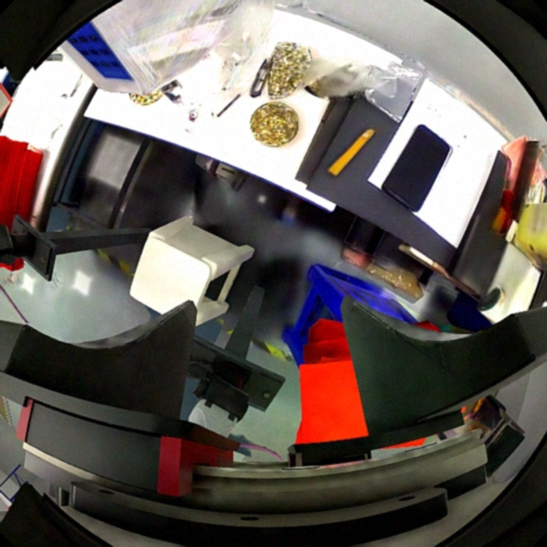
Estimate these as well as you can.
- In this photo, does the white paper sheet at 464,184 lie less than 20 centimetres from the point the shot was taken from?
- No
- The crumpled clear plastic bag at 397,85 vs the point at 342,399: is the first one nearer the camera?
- Yes
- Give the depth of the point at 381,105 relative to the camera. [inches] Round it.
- Maybe 15 inches.
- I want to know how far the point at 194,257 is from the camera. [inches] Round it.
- I'd estimate 31 inches.
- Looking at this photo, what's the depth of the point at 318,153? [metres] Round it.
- It's 0.42 metres away.
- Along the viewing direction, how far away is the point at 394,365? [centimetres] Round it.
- Roughly 8 centimetres from the viewpoint.
